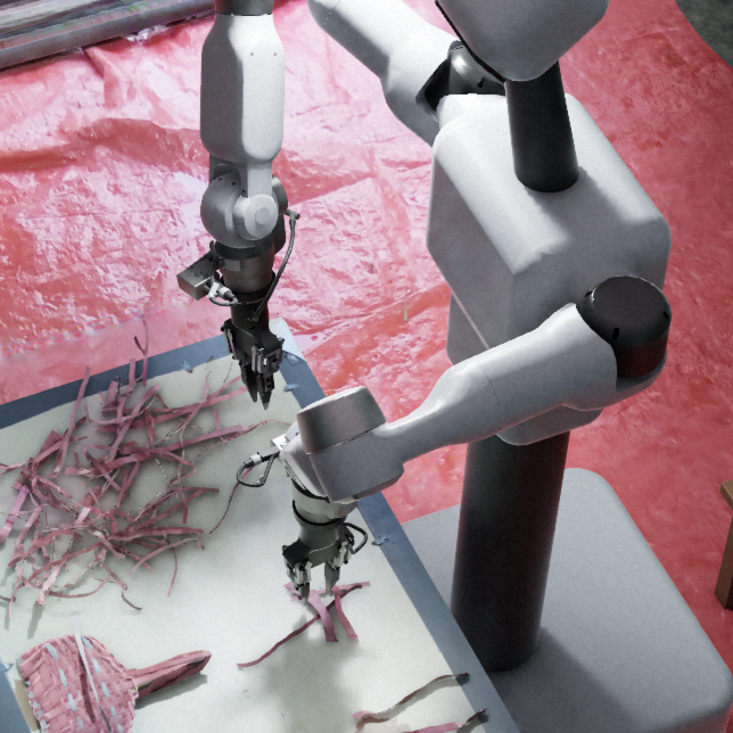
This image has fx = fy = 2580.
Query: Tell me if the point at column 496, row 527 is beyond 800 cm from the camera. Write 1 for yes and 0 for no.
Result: 0
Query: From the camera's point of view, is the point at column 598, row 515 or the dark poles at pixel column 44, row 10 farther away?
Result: the dark poles at pixel column 44, row 10
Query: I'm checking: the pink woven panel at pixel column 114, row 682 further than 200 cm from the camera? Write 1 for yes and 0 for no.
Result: 1
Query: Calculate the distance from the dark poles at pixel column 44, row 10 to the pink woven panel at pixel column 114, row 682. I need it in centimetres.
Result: 194 cm
